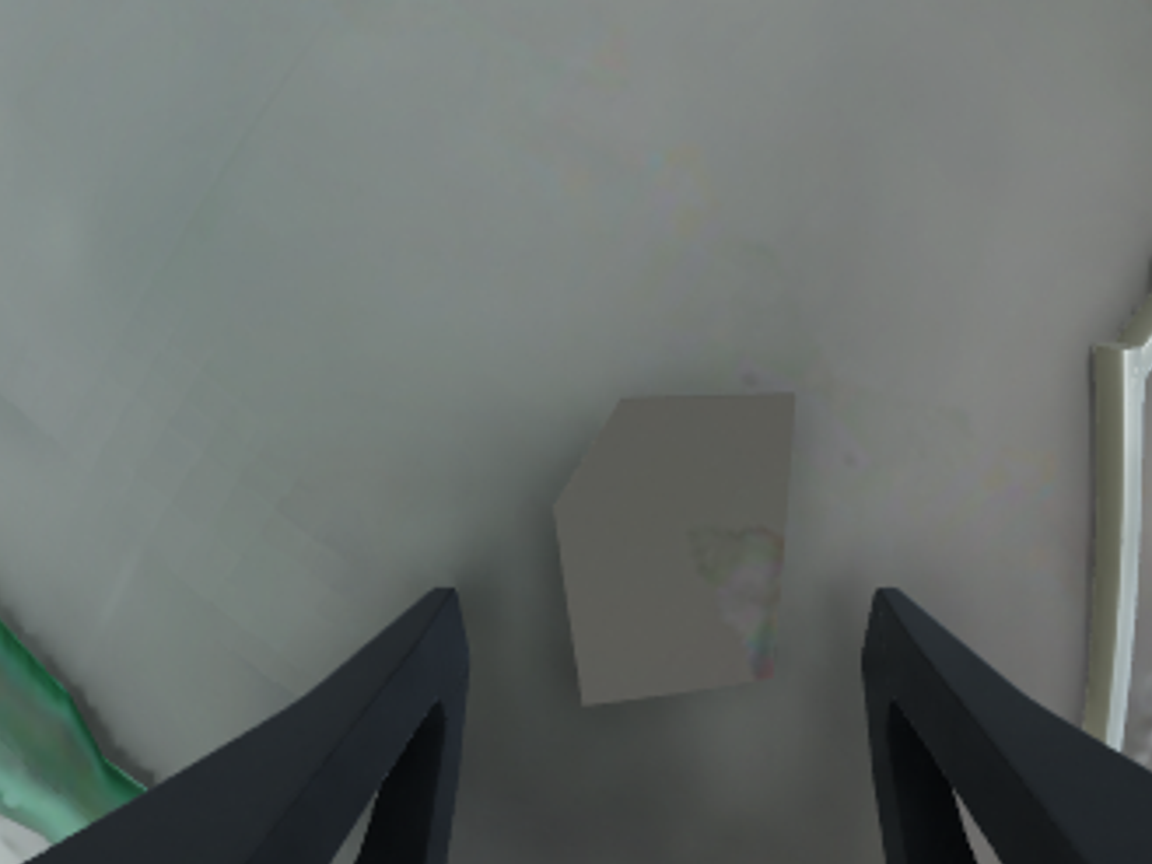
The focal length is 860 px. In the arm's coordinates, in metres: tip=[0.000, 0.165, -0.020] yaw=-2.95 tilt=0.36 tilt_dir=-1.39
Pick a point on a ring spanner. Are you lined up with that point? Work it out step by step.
Ring spanner: pixel (1111, 599)
Going straight down, the gripper lands at: (664, 568)
Offset right in the picture ~ 0.073 m
Offset up in the picture ~ -0.006 m
Picture right, in the arm's axes = (cos(yaw), sin(yaw)) = (cos(-2.95), sin(-2.95)) = (-0.982, -0.190)
Picture up, in the arm's axes = (-sin(yaw), cos(yaw)) = (0.190, -0.982)
Move = offset right * picture right + offset up * picture up = 0.073 * (-0.982, -0.190) + (-0.006) * (0.190, -0.982) = (-0.073, -0.008) m
Goal = tip + move = (0.000, 0.165) + (-0.073, -0.008) = (-0.073, 0.157) m
Length of the move = sqrt((-0.073)**2 + (-0.008)**2) = 0.073 m
Lined up (within 0.02 m)? 0.073 >= 0.02, so no
